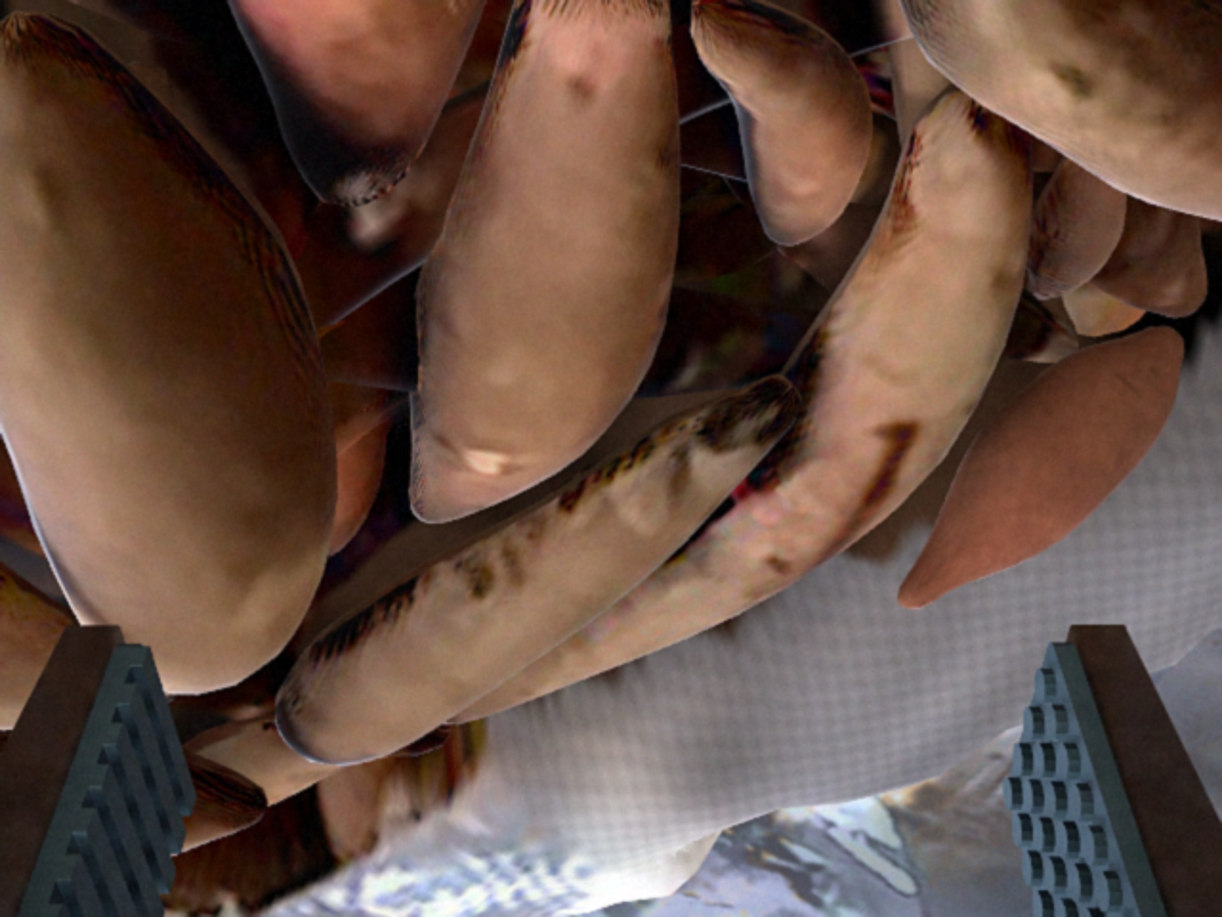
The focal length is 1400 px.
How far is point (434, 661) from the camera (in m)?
0.225
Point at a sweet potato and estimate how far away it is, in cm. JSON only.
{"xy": [548, 243], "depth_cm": 17.0}
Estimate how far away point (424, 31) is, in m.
0.153
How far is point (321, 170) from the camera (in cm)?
17.6
